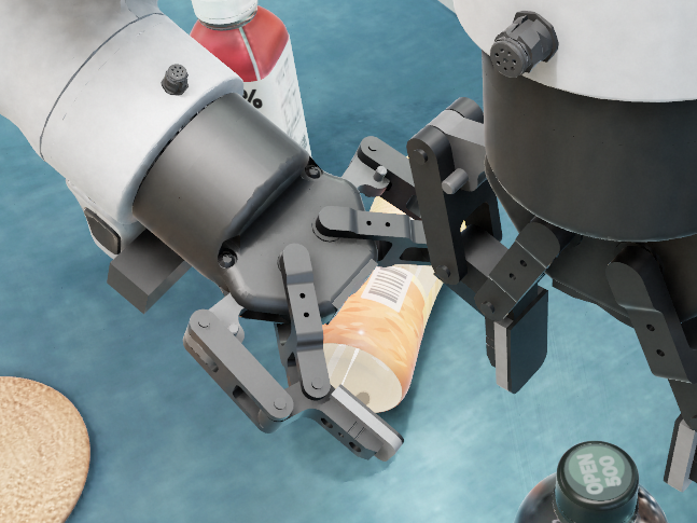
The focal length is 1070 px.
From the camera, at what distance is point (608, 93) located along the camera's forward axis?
0.217 meters

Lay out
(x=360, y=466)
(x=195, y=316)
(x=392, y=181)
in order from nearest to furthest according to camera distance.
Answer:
(x=195, y=316)
(x=392, y=181)
(x=360, y=466)

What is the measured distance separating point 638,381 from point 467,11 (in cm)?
45.8

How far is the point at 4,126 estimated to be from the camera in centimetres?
89.8

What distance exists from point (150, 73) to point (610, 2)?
0.293 meters

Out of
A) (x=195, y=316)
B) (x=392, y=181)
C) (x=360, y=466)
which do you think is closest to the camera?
(x=195, y=316)

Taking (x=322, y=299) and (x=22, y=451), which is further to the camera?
(x=22, y=451)

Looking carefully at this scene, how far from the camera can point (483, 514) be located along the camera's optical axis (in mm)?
596

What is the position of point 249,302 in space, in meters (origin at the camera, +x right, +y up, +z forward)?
(-0.043, -0.018, 0.467)

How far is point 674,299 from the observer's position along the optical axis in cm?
28.7

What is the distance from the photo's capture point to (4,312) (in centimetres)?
74.8

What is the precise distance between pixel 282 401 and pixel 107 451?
0.810 feet

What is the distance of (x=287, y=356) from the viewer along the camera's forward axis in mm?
476

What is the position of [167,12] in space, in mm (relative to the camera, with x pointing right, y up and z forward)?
(-167, 229, 994)

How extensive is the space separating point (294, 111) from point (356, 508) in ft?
0.909

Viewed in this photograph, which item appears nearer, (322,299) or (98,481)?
(322,299)

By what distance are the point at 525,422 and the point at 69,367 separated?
29.9cm

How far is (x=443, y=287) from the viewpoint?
2.358 feet

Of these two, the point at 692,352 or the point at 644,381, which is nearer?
the point at 692,352

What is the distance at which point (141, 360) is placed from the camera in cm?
70.3

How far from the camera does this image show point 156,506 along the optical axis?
624 mm

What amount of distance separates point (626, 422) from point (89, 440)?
1.072ft

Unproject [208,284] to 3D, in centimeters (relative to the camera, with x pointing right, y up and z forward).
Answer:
(-9.7, -1.6, 74.5)
